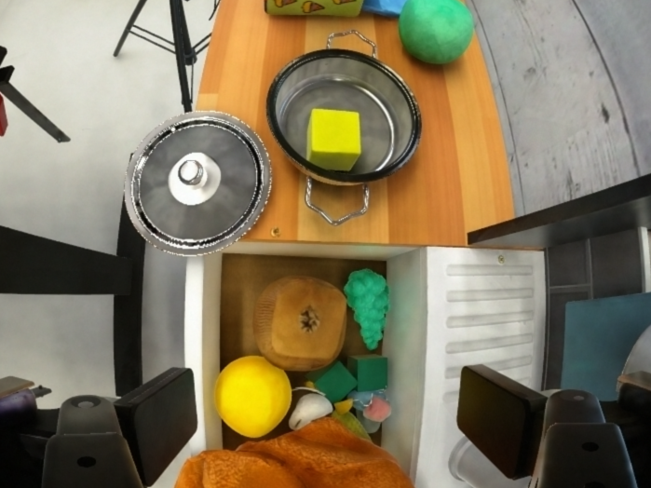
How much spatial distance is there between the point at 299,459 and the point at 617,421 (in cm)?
20.8

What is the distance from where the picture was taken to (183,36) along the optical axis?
1.968 ft

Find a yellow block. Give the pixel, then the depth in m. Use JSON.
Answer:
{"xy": [340, 133], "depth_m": 0.186}

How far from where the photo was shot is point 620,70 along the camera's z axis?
119 mm

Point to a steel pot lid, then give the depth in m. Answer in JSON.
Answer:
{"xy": [228, 167], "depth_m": 0.202}

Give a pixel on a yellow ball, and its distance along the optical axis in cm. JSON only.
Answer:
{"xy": [242, 391], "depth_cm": 21.4}

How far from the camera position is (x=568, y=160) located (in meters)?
0.17

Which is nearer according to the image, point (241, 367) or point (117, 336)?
point (241, 367)

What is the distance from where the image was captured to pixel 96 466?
0.02 m

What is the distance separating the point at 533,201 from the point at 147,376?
831 mm

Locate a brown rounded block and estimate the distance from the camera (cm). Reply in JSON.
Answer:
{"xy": [311, 332], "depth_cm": 23.5}

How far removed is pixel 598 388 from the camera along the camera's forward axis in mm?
134

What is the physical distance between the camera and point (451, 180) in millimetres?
230

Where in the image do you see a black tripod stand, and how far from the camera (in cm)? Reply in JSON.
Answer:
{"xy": [181, 50], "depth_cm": 54.3}

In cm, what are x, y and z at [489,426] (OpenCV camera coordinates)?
(4.3, 4.7, 7.0)

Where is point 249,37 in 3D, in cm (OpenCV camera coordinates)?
(-6.0, -16.5, 22.3)

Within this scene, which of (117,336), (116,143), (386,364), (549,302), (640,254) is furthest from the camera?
(116,143)

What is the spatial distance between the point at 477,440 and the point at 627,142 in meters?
0.18

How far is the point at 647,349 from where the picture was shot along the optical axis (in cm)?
8.1

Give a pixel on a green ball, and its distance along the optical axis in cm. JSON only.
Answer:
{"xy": [436, 31], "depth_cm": 19.8}

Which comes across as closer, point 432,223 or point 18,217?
point 432,223

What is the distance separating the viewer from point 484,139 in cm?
24.2

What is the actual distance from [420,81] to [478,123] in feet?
0.20
